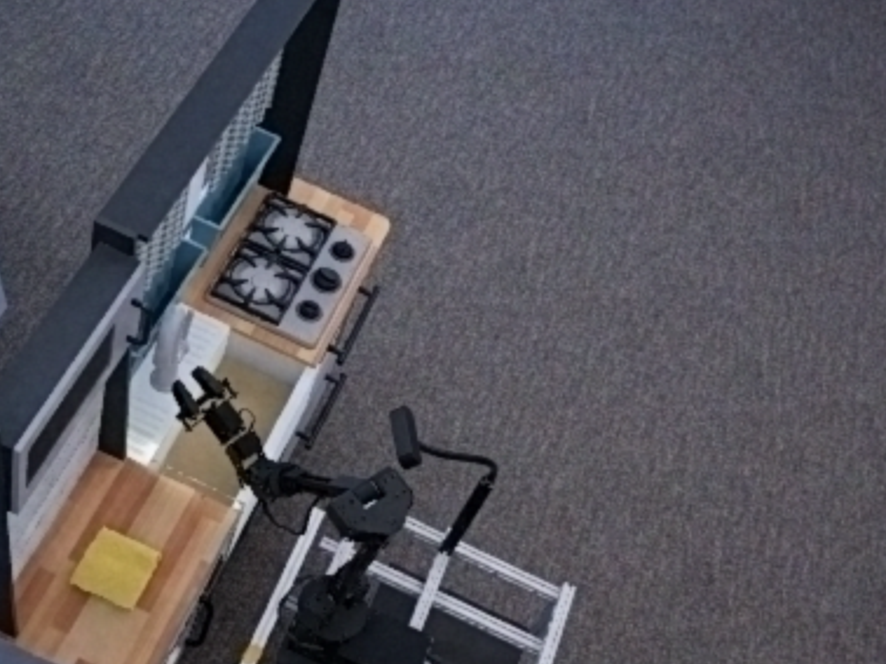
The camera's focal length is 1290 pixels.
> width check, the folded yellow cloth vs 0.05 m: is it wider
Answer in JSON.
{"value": true}
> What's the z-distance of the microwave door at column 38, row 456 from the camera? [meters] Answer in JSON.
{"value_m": 1.55}
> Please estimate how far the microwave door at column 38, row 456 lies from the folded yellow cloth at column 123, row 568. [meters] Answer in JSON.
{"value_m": 0.42}
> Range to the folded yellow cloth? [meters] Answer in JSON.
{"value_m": 1.91}
